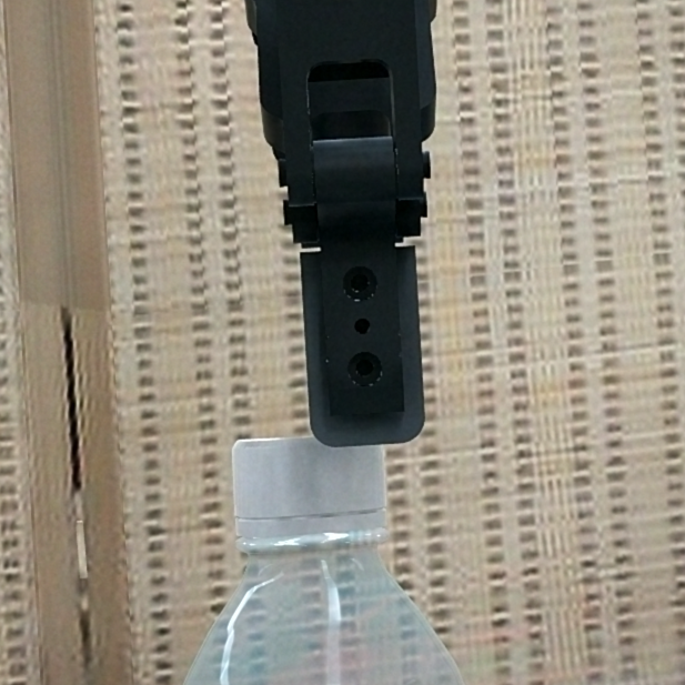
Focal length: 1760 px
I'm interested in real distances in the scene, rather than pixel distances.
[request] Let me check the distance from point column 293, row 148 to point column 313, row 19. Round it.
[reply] approx. 2 cm
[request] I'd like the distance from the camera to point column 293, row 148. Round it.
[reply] approx. 31 cm
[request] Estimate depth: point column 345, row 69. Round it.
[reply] approx. 35 cm
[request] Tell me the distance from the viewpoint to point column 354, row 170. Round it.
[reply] approx. 31 cm
